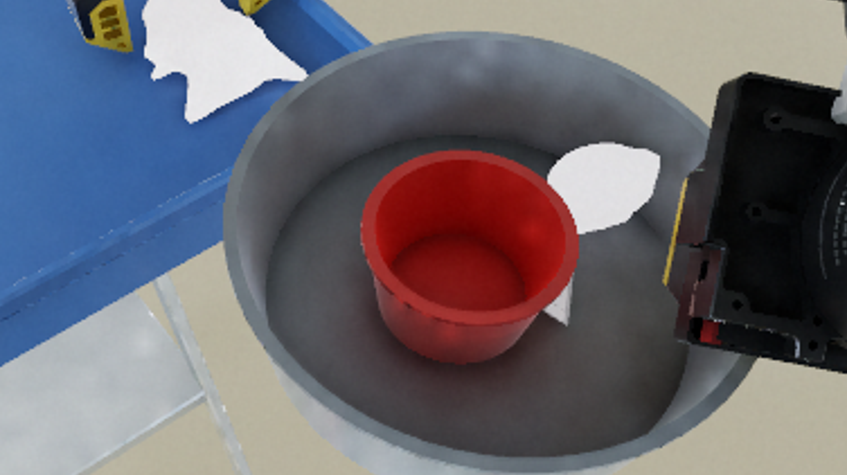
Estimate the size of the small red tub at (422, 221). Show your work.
Physical span ≈ 7.4 cm
Opposite edges: (385, 323), (536, 173)
Apparent span = √((536 - 385)² + (323 - 173)²) = 213 px
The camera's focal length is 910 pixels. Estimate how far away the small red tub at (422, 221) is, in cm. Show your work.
Depth = focal length × physical span / apparent span = 910 × 7.4 / 213 = 31.6 cm
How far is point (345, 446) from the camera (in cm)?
29.3
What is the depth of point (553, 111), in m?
0.362
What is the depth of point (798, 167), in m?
0.221
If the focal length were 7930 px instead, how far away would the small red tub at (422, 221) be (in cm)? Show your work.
Depth = focal length × physical span / apparent span = 7930 × 7.4 / 213 = 275.5 cm
